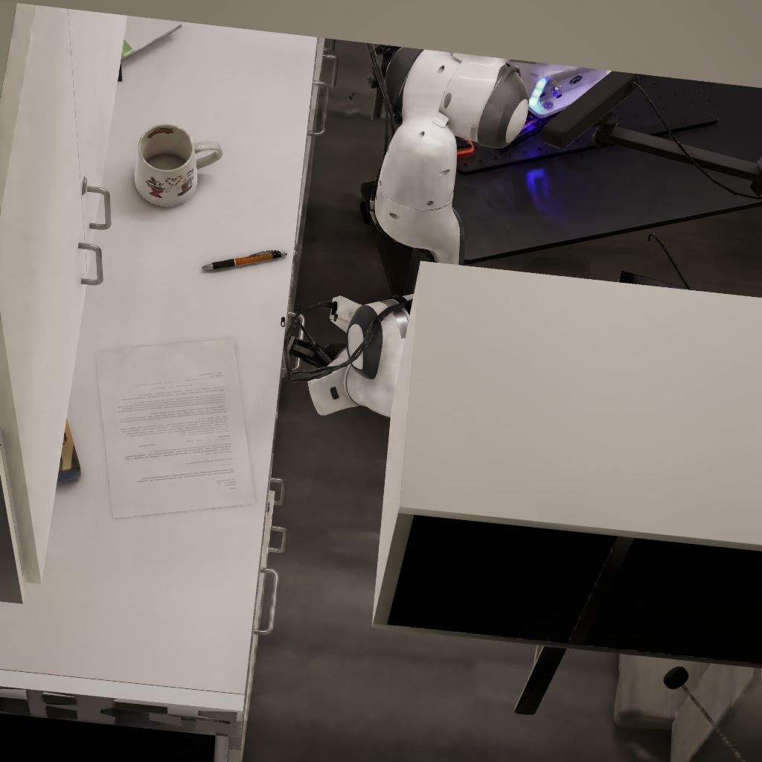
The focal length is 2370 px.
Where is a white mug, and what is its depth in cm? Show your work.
Position in the image: (172, 185)
Edge pixels: (158, 205), (186, 132)
Size in the image = √((186 − 158)² + (205 − 132)²) = 78 px
Real size ≈ 13.1 cm
Depth = focal length × real size ÷ size in the image = 2370 × 13.1 ÷ 78 = 398.0 cm
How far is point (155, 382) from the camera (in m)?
3.679
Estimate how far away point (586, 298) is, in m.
2.740
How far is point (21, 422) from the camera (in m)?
2.602
